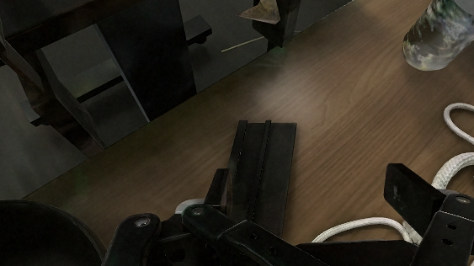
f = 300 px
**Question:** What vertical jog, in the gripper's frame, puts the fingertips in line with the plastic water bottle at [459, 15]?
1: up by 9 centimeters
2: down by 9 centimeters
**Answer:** 1: up by 9 centimeters

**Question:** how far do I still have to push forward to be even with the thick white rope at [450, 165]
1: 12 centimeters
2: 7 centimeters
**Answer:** 1: 12 centimeters

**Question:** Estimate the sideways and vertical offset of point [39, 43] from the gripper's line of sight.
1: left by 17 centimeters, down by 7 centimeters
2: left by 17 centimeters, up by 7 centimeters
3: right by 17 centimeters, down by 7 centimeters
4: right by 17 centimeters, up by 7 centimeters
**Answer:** 2: left by 17 centimeters, up by 7 centimeters

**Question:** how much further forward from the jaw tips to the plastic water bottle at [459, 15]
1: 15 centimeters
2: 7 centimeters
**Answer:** 1: 15 centimeters

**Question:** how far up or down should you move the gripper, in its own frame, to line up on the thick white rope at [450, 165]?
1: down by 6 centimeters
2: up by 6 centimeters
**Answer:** 1: down by 6 centimeters

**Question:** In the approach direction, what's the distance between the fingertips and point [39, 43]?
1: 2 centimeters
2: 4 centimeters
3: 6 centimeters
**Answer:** 3: 6 centimeters

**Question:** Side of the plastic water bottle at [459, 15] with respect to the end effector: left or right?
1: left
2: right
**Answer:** 2: right

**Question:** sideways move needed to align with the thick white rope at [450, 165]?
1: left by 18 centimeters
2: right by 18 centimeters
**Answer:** 2: right by 18 centimeters

